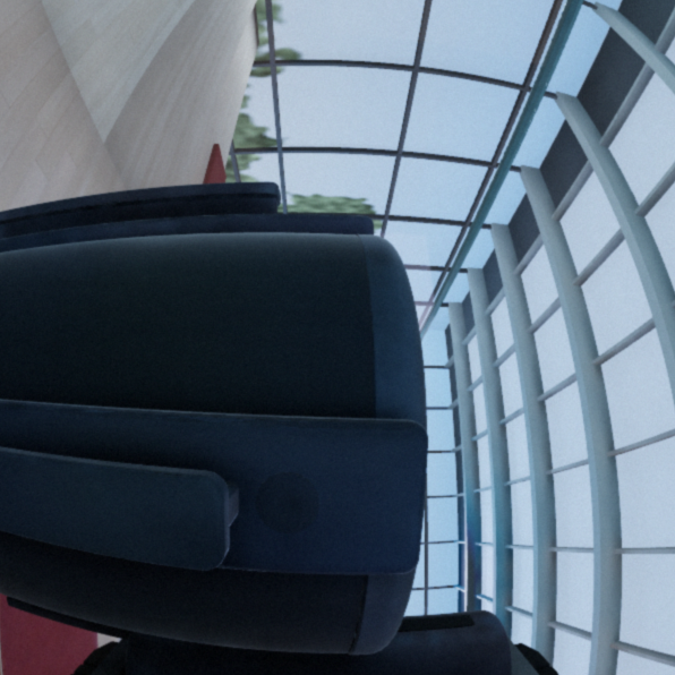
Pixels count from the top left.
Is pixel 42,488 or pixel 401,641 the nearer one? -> pixel 42,488
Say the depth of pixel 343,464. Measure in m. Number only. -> 0.030
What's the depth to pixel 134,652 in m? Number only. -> 0.050
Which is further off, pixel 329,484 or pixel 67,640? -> pixel 67,640
